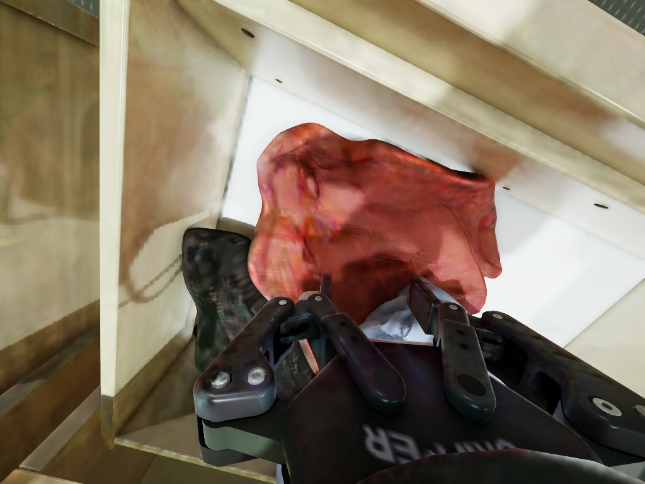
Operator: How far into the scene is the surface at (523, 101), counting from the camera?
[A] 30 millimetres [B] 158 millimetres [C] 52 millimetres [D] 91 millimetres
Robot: [D]
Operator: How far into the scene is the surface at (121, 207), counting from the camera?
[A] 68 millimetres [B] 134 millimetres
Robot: [B]
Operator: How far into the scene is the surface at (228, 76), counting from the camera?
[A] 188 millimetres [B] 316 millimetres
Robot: [A]
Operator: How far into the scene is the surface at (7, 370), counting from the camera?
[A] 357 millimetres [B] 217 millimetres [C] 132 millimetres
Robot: [B]
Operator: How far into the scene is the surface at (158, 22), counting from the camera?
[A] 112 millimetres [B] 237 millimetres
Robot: [A]
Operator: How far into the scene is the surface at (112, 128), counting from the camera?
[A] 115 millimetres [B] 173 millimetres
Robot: [A]
